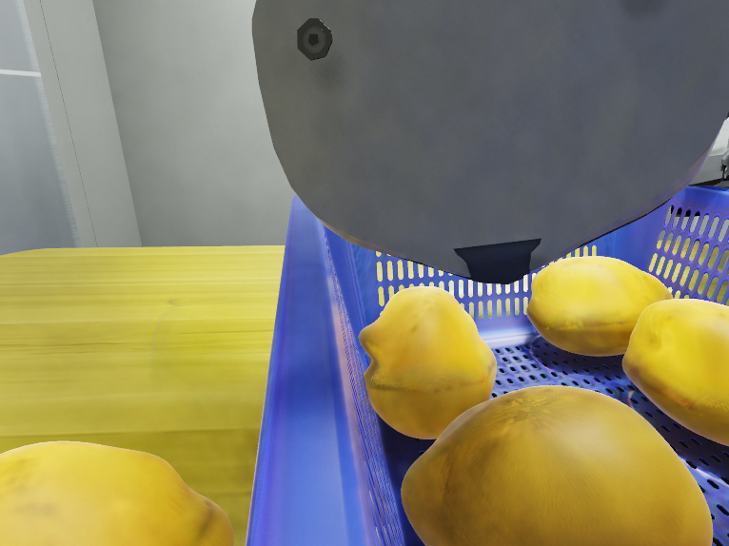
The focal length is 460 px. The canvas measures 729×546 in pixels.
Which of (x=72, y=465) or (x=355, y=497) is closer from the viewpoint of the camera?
(x=355, y=497)

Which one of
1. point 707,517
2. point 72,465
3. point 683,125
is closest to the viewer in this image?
point 683,125

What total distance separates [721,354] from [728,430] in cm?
3.2

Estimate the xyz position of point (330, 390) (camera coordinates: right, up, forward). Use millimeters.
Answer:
(-5, -20, 79)

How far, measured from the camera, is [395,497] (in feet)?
0.616

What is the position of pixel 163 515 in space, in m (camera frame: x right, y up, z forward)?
(-0.055, -0.068, 0.139)

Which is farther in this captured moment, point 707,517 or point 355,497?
point 707,517

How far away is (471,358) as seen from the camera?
0.664 ft

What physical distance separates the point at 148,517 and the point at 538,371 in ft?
0.706

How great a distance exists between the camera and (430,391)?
186 millimetres

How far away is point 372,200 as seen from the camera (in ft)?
0.210

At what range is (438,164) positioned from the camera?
0.060m

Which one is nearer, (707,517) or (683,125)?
(683,125)

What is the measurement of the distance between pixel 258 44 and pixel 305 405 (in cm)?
5.4

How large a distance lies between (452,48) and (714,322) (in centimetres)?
20.4

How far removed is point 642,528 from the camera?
0.095 m

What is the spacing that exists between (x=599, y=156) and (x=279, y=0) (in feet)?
0.151

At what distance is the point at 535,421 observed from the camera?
0.114m

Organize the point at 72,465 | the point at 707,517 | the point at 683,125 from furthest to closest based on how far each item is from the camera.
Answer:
the point at 72,465, the point at 707,517, the point at 683,125

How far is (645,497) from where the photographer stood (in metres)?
0.096

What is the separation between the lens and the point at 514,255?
0.059 meters

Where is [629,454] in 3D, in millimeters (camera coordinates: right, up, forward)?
(63, -42, 100)

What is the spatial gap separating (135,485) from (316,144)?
12.3 centimetres
